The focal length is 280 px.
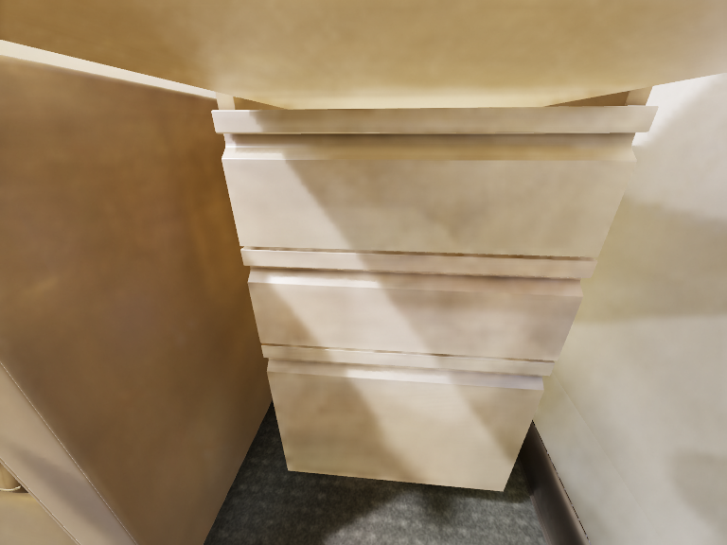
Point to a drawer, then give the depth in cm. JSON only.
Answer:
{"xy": [370, 173], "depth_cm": 27.3}

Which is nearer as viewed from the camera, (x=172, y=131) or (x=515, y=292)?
(x=515, y=292)

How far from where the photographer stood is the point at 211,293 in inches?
17.12

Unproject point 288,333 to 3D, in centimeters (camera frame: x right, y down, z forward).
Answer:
(-10.0, 8.1, 37.3)

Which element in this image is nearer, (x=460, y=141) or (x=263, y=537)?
(x=460, y=141)

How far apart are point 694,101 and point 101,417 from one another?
67.8cm

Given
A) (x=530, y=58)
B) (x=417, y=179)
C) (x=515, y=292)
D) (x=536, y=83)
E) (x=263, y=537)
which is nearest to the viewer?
(x=530, y=58)

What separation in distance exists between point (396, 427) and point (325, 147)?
408 mm

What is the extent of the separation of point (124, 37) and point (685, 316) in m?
0.47

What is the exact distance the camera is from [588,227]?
278 millimetres

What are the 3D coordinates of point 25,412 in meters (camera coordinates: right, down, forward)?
(-0.278, 0.115, 0.231)

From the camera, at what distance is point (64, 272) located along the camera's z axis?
0.783 feet

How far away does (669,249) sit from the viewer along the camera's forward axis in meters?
0.31

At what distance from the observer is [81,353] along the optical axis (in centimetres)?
25.5

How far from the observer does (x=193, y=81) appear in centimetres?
18.1

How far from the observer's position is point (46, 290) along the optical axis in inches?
8.93

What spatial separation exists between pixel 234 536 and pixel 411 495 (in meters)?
0.34

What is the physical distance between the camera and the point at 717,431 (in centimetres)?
25.7
